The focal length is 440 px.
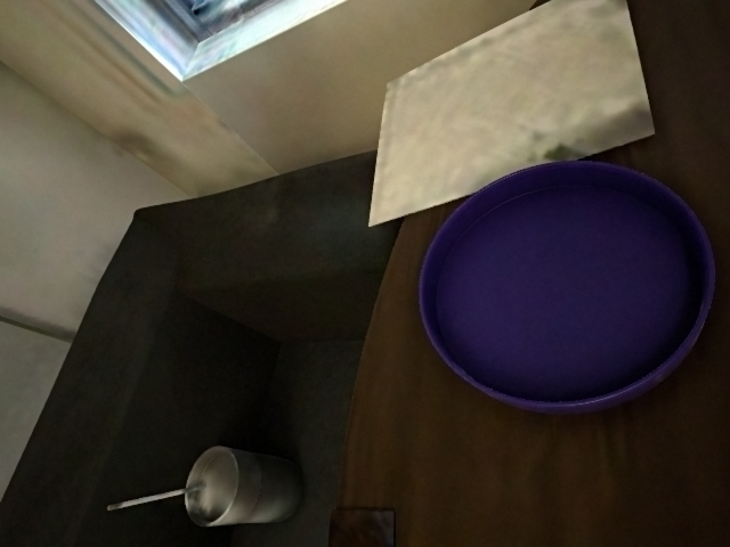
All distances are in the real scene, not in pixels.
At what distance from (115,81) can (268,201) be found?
0.566m

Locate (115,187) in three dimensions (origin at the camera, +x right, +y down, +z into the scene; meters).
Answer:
(-0.733, -0.253, 1.283)

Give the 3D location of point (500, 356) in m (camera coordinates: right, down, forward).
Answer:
(0.049, 0.030, 0.158)

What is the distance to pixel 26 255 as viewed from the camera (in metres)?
1.076

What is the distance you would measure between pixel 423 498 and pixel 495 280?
3.31 inches

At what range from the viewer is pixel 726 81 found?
0.538 feet

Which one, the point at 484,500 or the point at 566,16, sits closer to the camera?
the point at 484,500

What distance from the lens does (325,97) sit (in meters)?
1.012

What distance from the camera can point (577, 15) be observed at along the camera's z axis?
211 mm

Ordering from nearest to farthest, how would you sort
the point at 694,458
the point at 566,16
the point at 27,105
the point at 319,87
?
the point at 694,458 < the point at 566,16 < the point at 319,87 < the point at 27,105

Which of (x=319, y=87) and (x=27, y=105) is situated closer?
(x=319, y=87)

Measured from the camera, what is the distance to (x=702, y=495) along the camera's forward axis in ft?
0.382

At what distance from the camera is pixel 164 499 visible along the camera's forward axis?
0.878 meters

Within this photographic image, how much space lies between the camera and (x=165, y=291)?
3.048 feet

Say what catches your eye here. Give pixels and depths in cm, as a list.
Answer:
- purple jar lid [554,308]: 15.6 cm
- white rectangular sheet [491,123]: 21.1 cm

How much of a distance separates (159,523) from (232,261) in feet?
1.766

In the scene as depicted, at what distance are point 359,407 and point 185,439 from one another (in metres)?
0.891

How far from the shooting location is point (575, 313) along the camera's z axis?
0.151 meters
